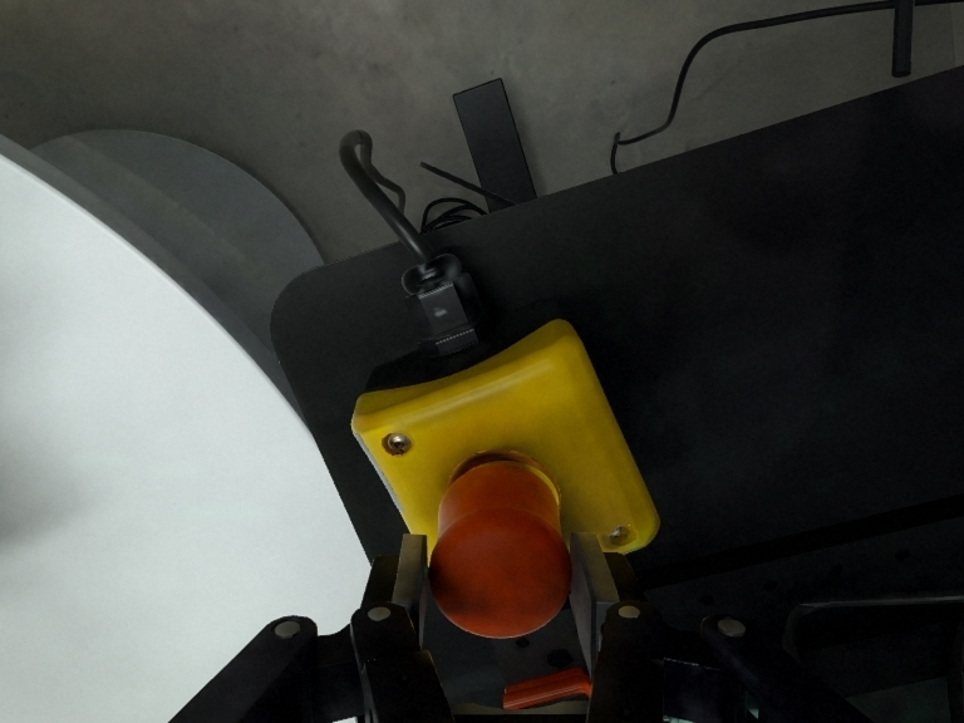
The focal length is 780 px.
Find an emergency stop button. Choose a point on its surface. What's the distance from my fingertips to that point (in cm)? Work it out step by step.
Where the fingertips would meet: pixel (498, 558), depth ≈ 21.2 cm
Emergency stop button: pixel (487, 544), depth ≈ 19.2 cm
Ahead = object depth − fingertip depth = 19.2 − 21.2 = -2.0 cm
Right of the fingertips ≈ -0.4 cm
Down from the fingertips ≈ -0.9 cm
Straight-line distance = √(ahead² + right² + down²) = √((-2.0)² + (-0.4)² + (-0.9)²) = 2.2 cm
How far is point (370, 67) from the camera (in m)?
1.037
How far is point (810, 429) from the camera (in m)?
0.293
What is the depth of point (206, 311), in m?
0.433
